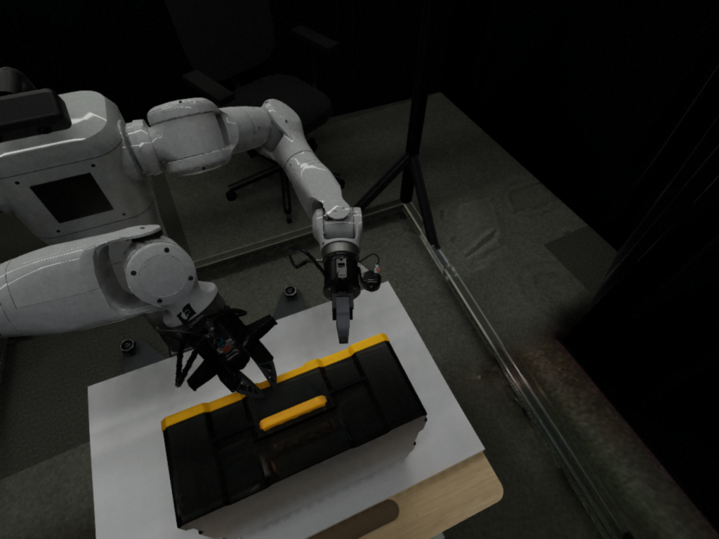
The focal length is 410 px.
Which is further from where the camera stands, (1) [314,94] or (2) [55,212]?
(1) [314,94]

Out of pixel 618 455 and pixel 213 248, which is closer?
pixel 618 455

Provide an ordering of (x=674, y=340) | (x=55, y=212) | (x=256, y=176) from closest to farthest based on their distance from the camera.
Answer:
1. (x=55, y=212)
2. (x=674, y=340)
3. (x=256, y=176)

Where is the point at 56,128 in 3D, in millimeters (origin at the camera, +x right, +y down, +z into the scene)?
(-428, -199, 585)

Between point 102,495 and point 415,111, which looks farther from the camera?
point 415,111

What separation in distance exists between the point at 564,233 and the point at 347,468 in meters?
2.05

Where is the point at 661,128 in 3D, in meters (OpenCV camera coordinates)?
(1.352, -0.630, 1.854)

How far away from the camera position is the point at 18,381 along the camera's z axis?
1775 mm

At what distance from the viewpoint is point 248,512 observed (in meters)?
0.67

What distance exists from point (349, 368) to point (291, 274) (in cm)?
146.6

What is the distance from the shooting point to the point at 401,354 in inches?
41.32

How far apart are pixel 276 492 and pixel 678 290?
138.2cm

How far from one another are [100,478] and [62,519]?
2.989 ft

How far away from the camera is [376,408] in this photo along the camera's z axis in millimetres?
663

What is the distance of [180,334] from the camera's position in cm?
55.6

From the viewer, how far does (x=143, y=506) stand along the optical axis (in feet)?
2.76

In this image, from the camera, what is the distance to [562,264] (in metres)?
2.18

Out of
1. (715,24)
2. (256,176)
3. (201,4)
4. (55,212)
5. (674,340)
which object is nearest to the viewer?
(55,212)

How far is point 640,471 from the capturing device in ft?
5.21

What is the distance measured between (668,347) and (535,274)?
0.76 metres

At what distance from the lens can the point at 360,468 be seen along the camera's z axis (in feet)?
2.53

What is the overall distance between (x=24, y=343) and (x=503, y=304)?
7.352 feet

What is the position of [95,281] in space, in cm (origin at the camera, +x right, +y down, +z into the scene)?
(-30.9, 1.4, 48.5)
